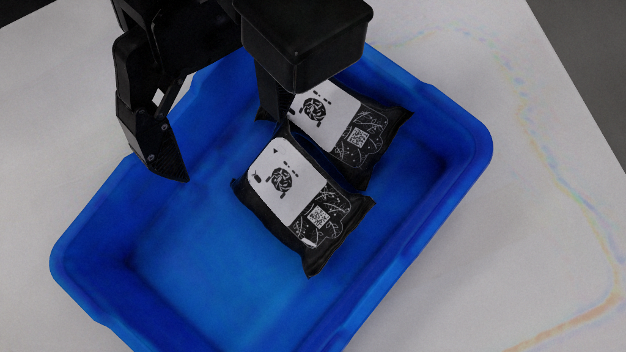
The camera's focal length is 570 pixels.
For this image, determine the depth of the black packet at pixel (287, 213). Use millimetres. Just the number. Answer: 495
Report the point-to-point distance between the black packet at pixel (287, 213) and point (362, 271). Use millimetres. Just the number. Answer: 88
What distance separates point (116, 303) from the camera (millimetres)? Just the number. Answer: 486
